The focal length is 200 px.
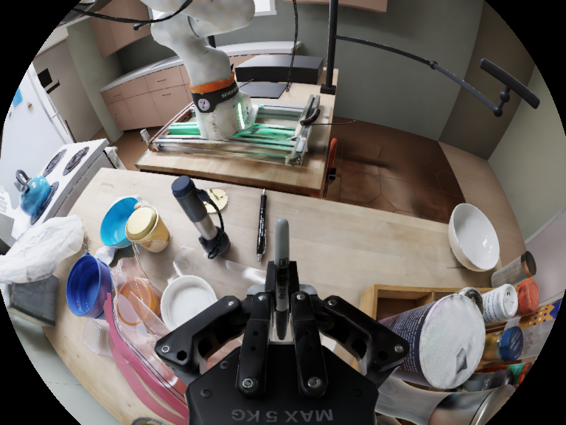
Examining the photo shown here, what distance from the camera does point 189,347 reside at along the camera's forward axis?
7.4cm

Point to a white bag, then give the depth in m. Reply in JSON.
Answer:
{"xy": [68, 229], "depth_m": 0.276}

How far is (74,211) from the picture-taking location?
38.4cm

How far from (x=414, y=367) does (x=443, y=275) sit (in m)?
0.247

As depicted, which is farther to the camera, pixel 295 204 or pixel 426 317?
pixel 295 204

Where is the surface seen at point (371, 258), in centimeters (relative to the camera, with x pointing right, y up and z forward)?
(14.5, -7.5, 30.1)

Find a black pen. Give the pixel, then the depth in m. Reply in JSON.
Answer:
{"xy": [261, 243], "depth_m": 0.313}

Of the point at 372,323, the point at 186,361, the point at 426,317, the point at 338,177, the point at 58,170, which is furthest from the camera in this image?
the point at 338,177

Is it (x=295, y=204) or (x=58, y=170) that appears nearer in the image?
(x=295, y=204)

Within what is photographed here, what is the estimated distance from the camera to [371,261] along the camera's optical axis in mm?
298

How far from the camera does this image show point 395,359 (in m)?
0.066

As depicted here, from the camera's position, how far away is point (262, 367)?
0.217 feet

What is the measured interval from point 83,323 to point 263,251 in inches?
16.33

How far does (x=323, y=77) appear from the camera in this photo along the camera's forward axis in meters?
0.955

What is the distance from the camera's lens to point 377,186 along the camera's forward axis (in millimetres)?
1590

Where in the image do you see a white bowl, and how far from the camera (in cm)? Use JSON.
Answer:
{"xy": [477, 255], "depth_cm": 26.9}

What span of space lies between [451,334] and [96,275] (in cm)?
50.4

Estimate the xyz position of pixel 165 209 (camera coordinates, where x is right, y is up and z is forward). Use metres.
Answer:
(-0.245, 0.007, 0.373)

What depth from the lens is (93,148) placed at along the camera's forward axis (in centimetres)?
58.4

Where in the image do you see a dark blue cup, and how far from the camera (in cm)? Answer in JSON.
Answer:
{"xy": [85, 279], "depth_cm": 23.3}

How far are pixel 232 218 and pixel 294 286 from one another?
252 millimetres
